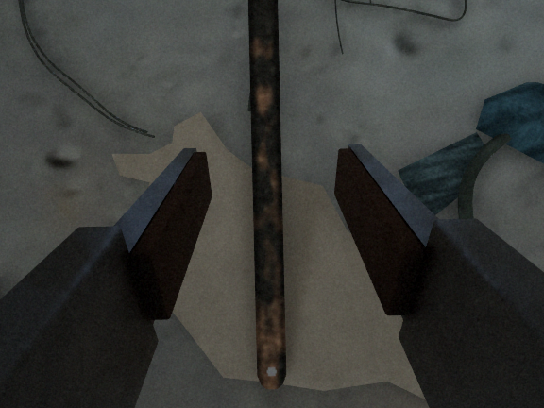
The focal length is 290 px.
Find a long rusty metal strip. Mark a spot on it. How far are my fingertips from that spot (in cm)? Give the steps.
Where the fingertips would meet: pixel (272, 172), depth ≈ 8.7 cm
Long rusty metal strip: pixel (265, 95), depth ≈ 11.8 cm
Forward = object depth - fingertip depth = 11.8 - 8.7 = 3.1 cm
Right of the fingertips ≈ -0.2 cm
Down from the fingertips ≈ -3.4 cm
Total distance = sqrt(forward^2 + right^2 + down^2) = sqrt(3.1^2 + (-0.2)^2 + (-3.4)^2) = 4.6 cm
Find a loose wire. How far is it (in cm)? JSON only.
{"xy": [21, 7], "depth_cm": 14.9}
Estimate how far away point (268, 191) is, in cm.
11.8
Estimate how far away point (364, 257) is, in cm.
6.2
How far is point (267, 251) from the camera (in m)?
0.118
